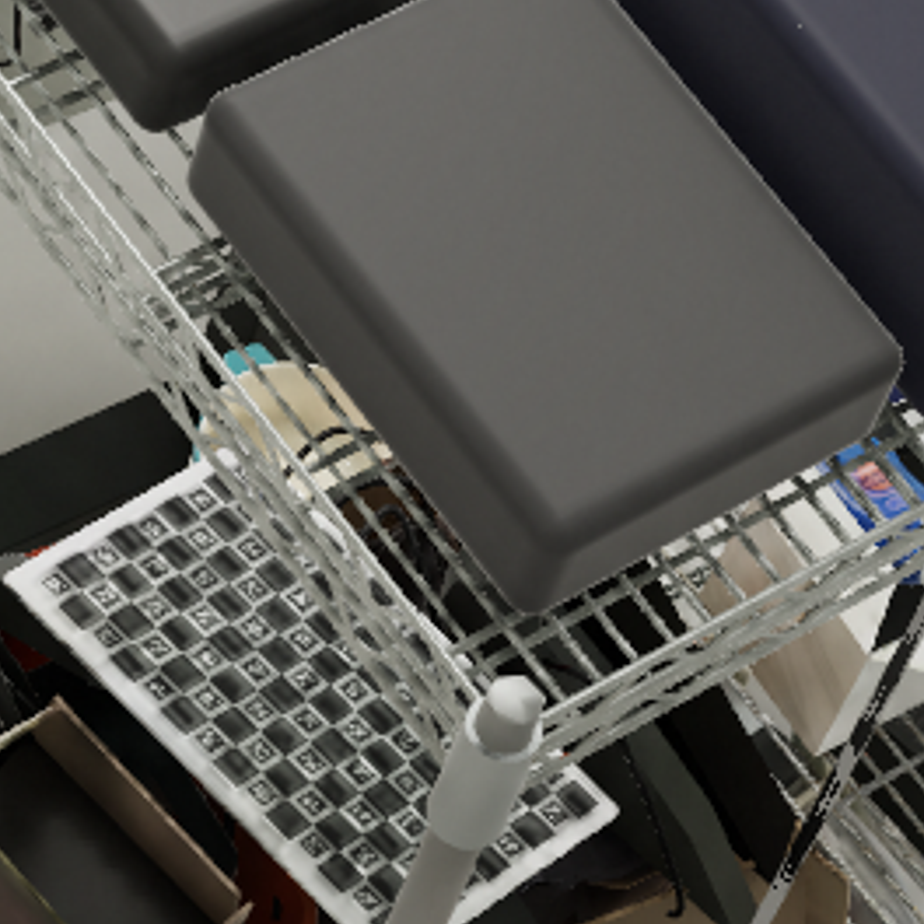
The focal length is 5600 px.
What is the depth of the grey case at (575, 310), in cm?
243.8
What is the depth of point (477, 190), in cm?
238.9
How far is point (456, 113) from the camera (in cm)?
240.8
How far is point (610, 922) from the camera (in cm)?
304.8
